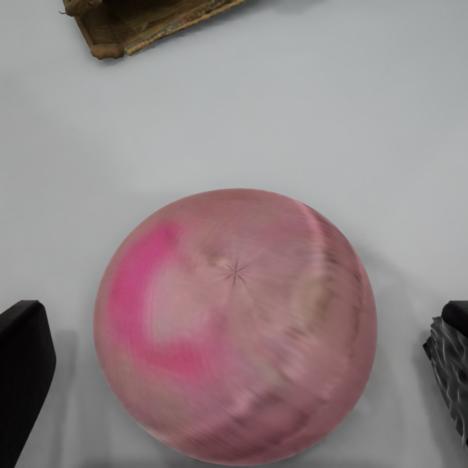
Along the approach vector, what's the offset from the TCP to the spot at (86,33)? [centimeters] Roughly is fine.
Answer: 10
In 3D, how far are the fingertips from the spot at (142,9)? [centimeters] Roughly is fine.
Answer: 14
How far is the spot at (102,47) beyond where the jaws currently end, along the gripper axis? [centimeters] Roughly is fine.
Answer: 10
In the gripper's frame, what is the left/right and up/down move toward the spot at (102,47)? [centimeters] Roughly is fine.
Answer: 5 to the left, 6 up
